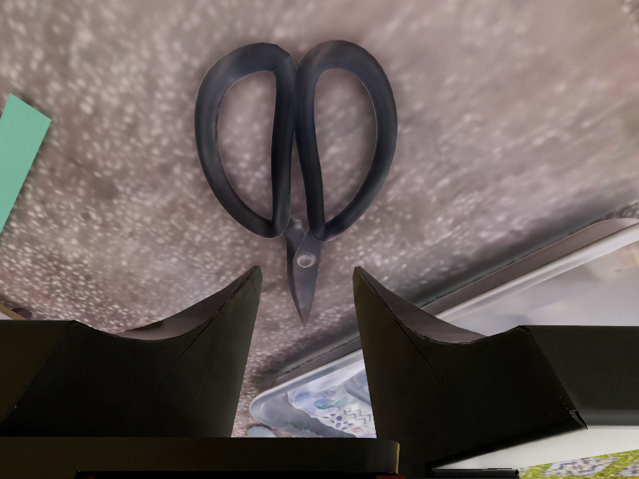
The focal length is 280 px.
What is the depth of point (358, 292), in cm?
13.3
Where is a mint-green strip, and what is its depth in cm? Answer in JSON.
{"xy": [3, 181], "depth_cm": 13.2}
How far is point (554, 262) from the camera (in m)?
0.128
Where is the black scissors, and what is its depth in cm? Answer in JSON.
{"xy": [303, 93], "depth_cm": 10.5}
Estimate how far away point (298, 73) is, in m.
0.102
